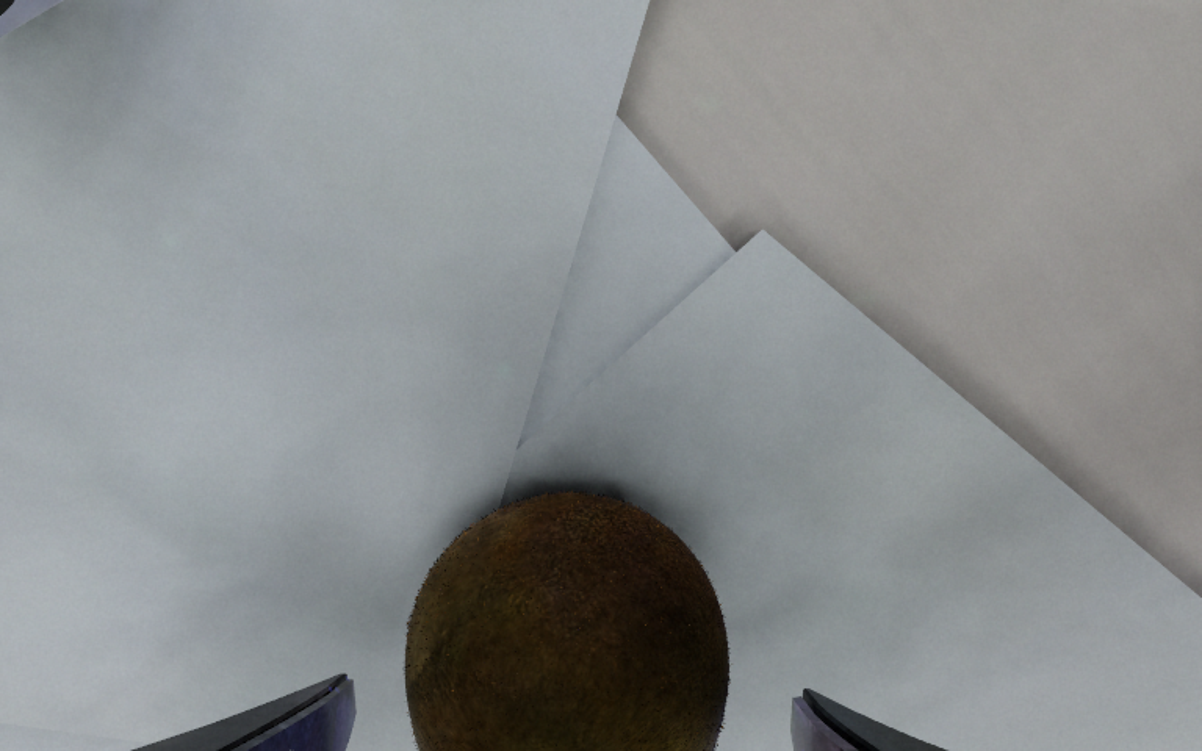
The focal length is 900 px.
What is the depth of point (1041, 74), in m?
0.13
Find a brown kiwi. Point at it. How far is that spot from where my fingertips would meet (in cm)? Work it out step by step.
Where the fingertips would meet: at (572, 682), depth ≈ 16.1 cm
Brown kiwi: at (521, 618), depth ≈ 13.7 cm
Ahead = object depth - fingertip depth = 13.7 - 16.1 = -2.4 cm
Right of the fingertips ≈ -0.7 cm
Down from the fingertips ≈ -1.8 cm
Straight-line distance = √(ahead² + right² + down²) = √((-2.4)² + (-0.7)² + (-1.8)²) = 3.1 cm
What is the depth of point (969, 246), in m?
0.15
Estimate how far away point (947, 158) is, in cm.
13.8
